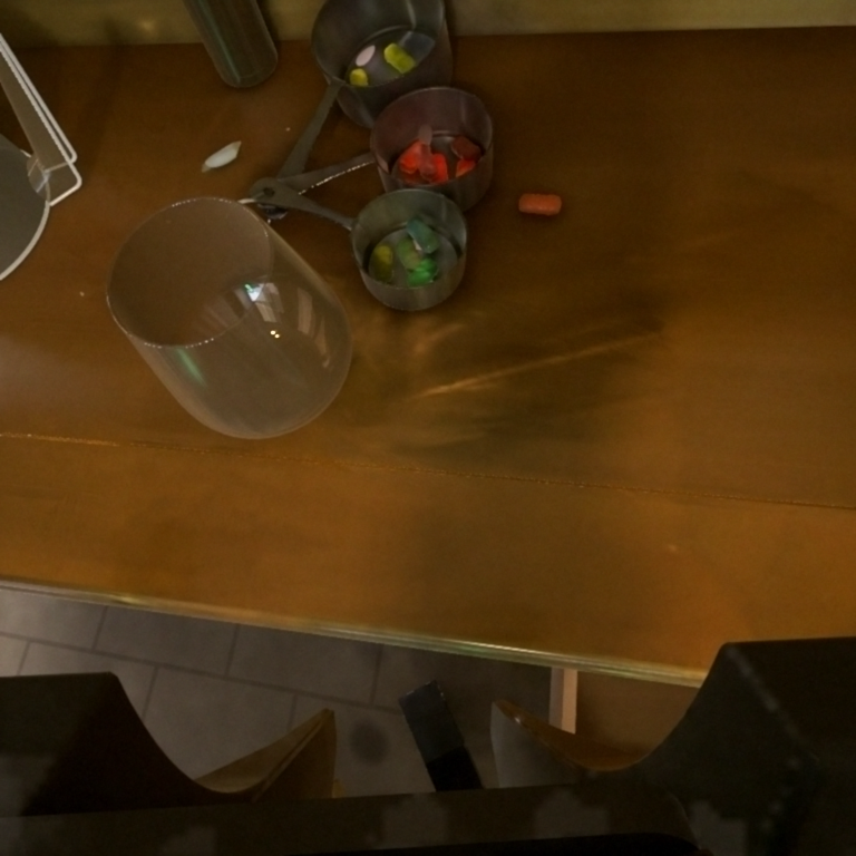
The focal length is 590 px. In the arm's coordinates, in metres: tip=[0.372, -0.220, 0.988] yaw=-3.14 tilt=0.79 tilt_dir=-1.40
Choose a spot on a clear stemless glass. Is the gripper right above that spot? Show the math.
Clear stemless glass: pixel (269, 347)
Where the gripper would land: (494, 636)
Gap right in the picture ≈ -0.061 m
Gap up in the picture ≈ 0.131 m
Picture right, in the arm's axes = (cos(yaw), sin(yaw)) = (cos(-3.14), sin(-3.14)) = (-1.000, -0.002)
Picture up, in the arm's axes = (-sin(yaw), cos(yaw)) = (0.002, -1.000)
Move = gap right × picture right + gap up × picture up = -0.061 × (-1.000, -0.002) + 0.131 × (0.002, -1.000) = (0.061, -0.131) m
Target = tip + move = (0.372, -0.220) + (0.061, -0.131) = (0.433, -0.351) m
Length of the move = √(0.061² + (-0.131)²) = 0.145 m
Lined up (within 0.02 m)? 0.145 ≥ 0.02, so no
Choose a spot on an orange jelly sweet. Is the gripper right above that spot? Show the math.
Orange jelly sweet: pixel (542, 206)
Where the gripper would land: (494, 636)
Gap right in the picture ≈ 0.065 m
Gap up in the picture ≈ 0.249 m
Picture right, in the arm's axes = (cos(yaw), sin(yaw)) = (cos(-3.14), sin(-3.14)) = (-1.000, -0.002)
Picture up, in the arm's axes = (-sin(yaw), cos(yaw)) = (0.002, -1.000)
Move = gap right × picture right + gap up × picture up = 0.065 × (-1.000, -0.002) + 0.249 × (0.002, -1.000) = (-0.065, -0.249) m
Target = tip + move = (0.372, -0.220) + (-0.065, -0.249) = (0.307, -0.469) m
Length of the move = √((-0.065)² + (-0.249)²) = 0.257 m
Lined up (within 0.02 m)? 0.257 ≥ 0.02, so no
